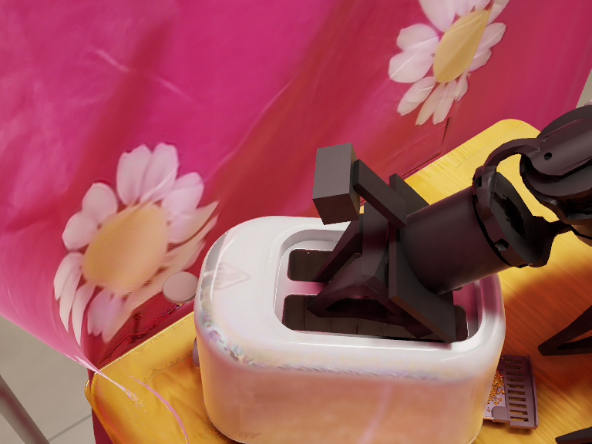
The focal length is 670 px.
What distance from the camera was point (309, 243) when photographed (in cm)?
51.9

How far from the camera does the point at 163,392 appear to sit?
60.4 centimetres

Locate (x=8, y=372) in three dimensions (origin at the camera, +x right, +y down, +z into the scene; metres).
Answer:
(-0.624, 0.327, 1.447)

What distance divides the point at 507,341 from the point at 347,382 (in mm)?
242

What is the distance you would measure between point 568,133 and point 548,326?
331 millimetres

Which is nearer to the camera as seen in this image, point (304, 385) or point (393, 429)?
point (304, 385)

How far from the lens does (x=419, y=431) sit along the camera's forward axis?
507mm

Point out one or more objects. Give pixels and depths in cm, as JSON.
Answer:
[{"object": "crumbs", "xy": [499, 377], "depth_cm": 59.0}, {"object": "crumb tray", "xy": [530, 403], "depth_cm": 57.3}]

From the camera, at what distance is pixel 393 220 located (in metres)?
0.409

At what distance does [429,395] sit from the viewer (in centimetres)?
46.3

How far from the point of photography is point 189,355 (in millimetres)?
628

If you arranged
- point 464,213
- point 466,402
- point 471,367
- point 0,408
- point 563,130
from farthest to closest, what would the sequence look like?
point 0,408 → point 466,402 → point 471,367 → point 464,213 → point 563,130

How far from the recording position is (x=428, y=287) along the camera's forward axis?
0.428m

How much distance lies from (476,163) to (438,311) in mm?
402

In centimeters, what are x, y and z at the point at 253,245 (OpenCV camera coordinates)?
(-3.2, 1.8, 50.1)

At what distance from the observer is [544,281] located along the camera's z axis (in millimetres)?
679

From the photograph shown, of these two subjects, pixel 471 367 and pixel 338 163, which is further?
pixel 471 367

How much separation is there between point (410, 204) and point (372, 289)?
0.069m
